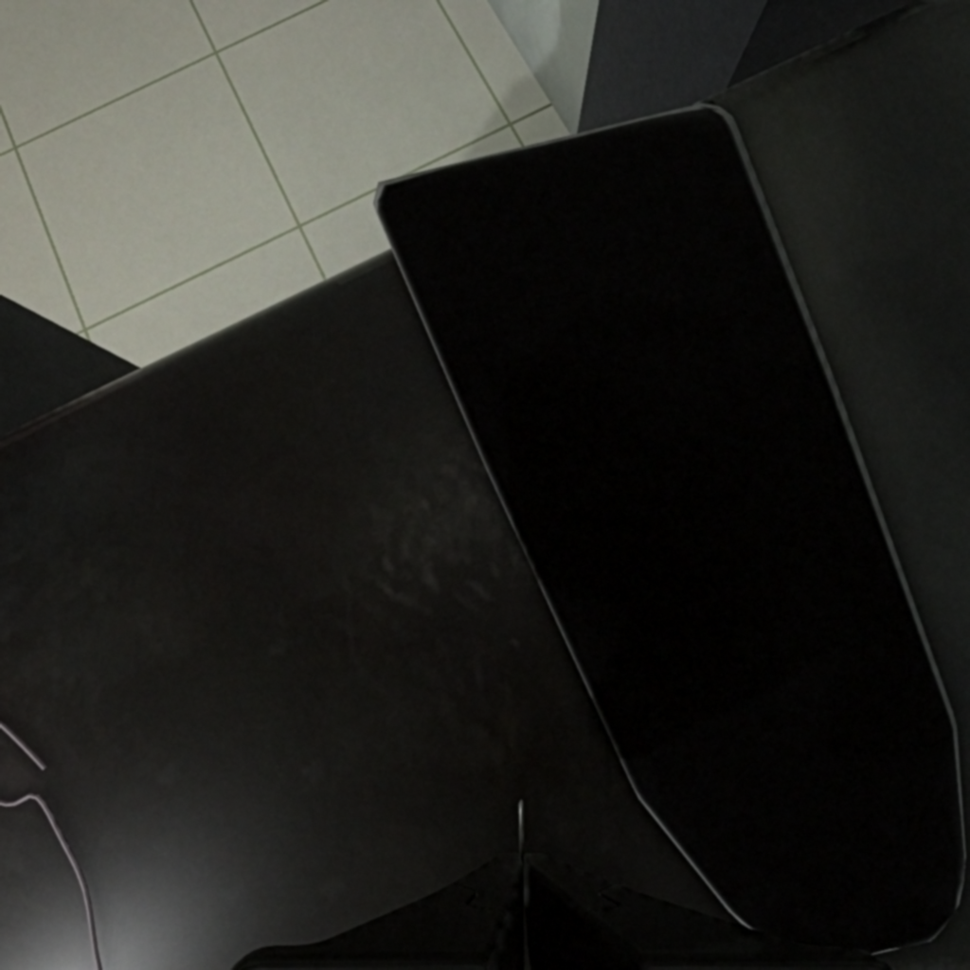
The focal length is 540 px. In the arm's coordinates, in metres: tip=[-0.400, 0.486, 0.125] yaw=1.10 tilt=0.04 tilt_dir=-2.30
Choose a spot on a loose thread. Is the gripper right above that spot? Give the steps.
Loose thread: pixel (96, 951)
Going straight down, the gripper lands at: (520, 817)
Gap right in the image ≈ -0.113 m
Gap up in the image ≈ -0.034 m
Image right, in the arm's axes = (cos(yaw), sin(yaw)) = (cos(1.10), sin(1.10)) = (0.454, 0.891)
Image up, in the arm's axes = (-sin(yaw), cos(yaw)) = (-0.891, 0.454)
Move = gap right × image right + gap up × image up = -0.113 × (0.454, 0.891) + (-0.034) × (-0.891, 0.454) = (-0.021, -0.116) m
Goal = tip + move = (-0.400, 0.486) + (-0.021, -0.116) = (-0.421, 0.370) m
Length of the move = √((-0.021)² + (-0.116)²) = 0.118 m
Lined up (within 0.02 m)? 0.118 ≥ 0.02, so no
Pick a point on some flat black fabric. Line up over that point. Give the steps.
Flat black fabric: pixel (741, 585)
Going straight down, the gripper lands at: (520, 817)
Gap right in the image ≈ 0.058 m
Gap up in the image ≈ 0.062 m
Image right, in the arm's axes = (cos(yaw), sin(yaw)) = (cos(1.10), sin(1.10)) = (0.454, 0.891)
Image up, in the arm's axes = (-sin(yaw), cos(yaw)) = (-0.891, 0.454)
Move = gap right × image right + gap up × image up = 0.058 × (0.454, 0.891) + 0.062 × (-0.891, 0.454) = (-0.029, 0.080) m
Goal = tip + move = (-0.400, 0.486) + (-0.029, 0.080) = (-0.429, 0.566) m
Length of the move = √((-0.029)² + 0.080²) = 0.085 m
Lined up before the move (within 0.02 m)? 0.085 ≥ 0.02, so no
